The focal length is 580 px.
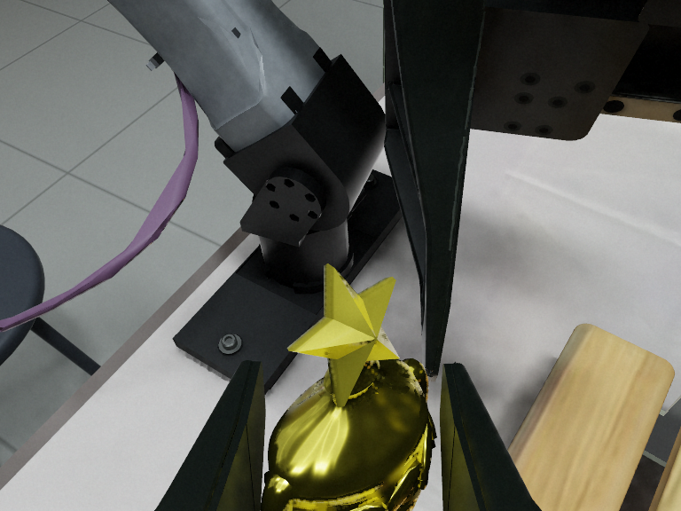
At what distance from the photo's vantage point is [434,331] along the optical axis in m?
0.14

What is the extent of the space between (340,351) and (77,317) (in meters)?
1.40

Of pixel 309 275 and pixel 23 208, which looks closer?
pixel 309 275

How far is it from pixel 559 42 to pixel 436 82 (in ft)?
0.15

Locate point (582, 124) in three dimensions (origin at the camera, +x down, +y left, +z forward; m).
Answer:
(-0.039, -0.071, 0.167)

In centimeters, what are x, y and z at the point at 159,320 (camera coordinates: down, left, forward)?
(4.9, 13.7, 44.1)

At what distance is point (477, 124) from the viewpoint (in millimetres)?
177

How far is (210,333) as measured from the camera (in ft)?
1.27

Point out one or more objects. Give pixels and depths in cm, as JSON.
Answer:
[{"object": "gold trophy", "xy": [362, 392], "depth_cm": 7.3}]

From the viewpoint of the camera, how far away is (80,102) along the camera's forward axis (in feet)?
6.06

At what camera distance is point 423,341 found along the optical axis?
0.483ft

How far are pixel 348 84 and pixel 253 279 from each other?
0.16 m

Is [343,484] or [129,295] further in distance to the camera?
[129,295]

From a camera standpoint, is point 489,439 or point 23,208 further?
point 23,208

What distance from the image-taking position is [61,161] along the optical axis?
65.88 inches

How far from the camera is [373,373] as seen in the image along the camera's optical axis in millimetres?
73

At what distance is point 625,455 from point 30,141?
184.7 centimetres

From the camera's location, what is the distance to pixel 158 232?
283mm
